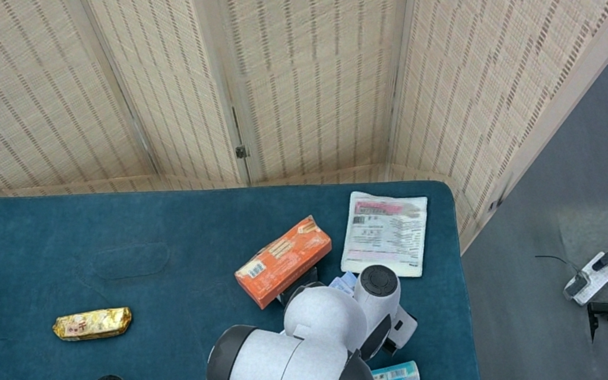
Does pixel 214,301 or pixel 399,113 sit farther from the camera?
Pixel 399,113.
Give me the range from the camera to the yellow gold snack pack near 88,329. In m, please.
1.5 m.
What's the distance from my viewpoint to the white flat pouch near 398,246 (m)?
1.6 m.
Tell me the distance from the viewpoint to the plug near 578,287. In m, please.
2.2 m.
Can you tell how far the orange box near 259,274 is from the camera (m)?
1.4 m.
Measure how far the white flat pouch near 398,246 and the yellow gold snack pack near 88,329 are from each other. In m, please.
0.8 m.
